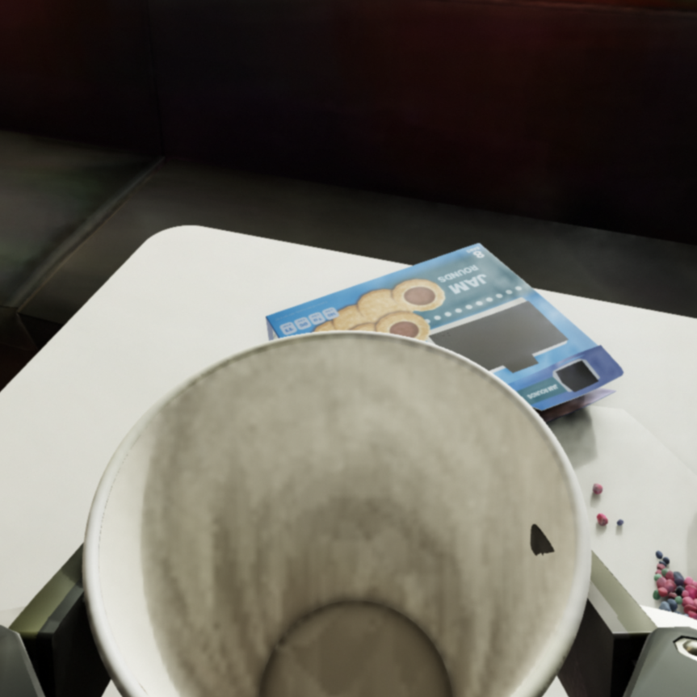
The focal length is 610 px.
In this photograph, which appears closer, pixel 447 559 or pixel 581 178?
pixel 447 559

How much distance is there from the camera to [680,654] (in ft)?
0.260

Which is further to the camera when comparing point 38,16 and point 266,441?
point 38,16

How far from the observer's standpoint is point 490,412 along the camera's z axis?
0.131m

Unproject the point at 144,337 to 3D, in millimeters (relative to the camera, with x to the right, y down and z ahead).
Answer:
(-168, -9, 500)

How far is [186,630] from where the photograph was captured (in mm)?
139

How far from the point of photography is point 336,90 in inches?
41.69

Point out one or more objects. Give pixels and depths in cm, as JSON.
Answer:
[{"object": "paper cup", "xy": [326, 461], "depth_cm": 16.5}]

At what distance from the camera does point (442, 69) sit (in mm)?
990

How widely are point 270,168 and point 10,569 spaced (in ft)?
3.112

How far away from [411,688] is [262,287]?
1.327 feet

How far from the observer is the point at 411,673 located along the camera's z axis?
7.38 inches

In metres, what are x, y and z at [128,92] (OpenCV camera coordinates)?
(-0.432, -0.504, 1.186)

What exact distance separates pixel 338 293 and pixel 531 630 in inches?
14.81

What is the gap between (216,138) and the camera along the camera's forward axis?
1.177m

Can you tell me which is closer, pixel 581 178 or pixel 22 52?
pixel 581 178

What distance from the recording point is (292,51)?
3.440ft

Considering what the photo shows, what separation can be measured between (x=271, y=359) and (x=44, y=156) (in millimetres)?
1320
